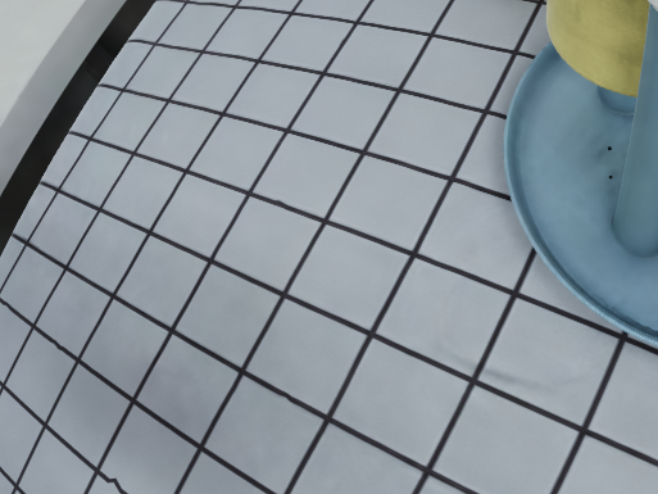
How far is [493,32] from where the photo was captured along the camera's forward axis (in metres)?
0.30

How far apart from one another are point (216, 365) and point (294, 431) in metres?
0.05

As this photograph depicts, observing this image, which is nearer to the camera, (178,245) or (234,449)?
(234,449)

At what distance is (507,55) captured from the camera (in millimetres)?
291

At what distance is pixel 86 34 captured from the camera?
453 millimetres

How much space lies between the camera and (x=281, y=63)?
1.128 feet

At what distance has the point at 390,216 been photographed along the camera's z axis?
0.28m

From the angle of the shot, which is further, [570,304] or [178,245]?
[178,245]

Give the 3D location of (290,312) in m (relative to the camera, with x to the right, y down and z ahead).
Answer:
(-0.017, 0.029, 0.274)

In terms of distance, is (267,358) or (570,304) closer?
(570,304)

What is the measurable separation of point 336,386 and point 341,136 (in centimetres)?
12.4

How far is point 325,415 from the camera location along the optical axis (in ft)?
0.81

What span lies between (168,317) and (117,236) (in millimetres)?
67

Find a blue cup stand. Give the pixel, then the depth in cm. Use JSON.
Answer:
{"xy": [612, 189], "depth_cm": 24.0}

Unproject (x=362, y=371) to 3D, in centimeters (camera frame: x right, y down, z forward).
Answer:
(1.4, 5.1, 25.0)

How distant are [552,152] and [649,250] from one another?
63mm

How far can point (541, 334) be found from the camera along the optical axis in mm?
230

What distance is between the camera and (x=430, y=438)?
22.9cm
